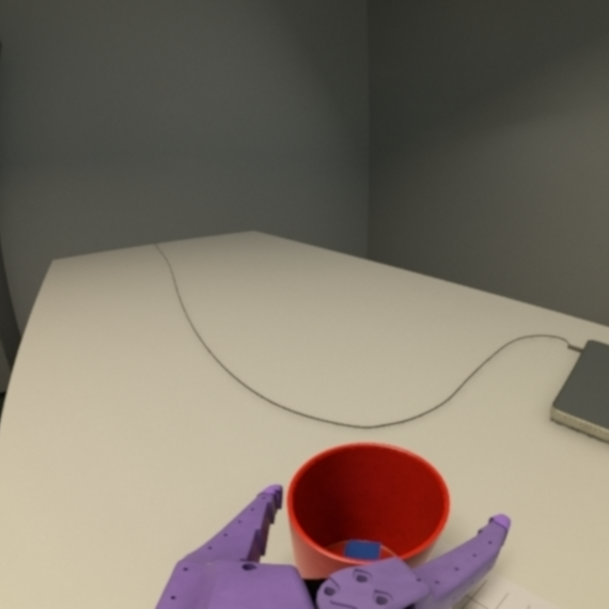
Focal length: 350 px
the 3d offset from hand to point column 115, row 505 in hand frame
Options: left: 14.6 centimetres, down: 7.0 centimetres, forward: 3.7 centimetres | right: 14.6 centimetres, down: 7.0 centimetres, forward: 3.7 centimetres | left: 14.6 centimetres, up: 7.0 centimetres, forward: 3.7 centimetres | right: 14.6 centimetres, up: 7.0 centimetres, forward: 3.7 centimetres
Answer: left: 14.6 centimetres, down: 7.0 centimetres, forward: 3.7 centimetres
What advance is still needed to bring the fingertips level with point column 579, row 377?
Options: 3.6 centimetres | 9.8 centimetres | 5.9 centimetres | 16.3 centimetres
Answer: 16.3 centimetres
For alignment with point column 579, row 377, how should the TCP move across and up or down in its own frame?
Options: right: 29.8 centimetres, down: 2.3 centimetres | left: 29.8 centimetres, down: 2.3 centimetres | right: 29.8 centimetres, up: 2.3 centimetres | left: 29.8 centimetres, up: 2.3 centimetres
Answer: right: 29.8 centimetres, down: 2.3 centimetres
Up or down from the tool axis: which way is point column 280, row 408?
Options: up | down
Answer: down
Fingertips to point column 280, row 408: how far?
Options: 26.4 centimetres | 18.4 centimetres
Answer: 18.4 centimetres
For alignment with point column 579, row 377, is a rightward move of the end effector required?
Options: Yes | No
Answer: Yes
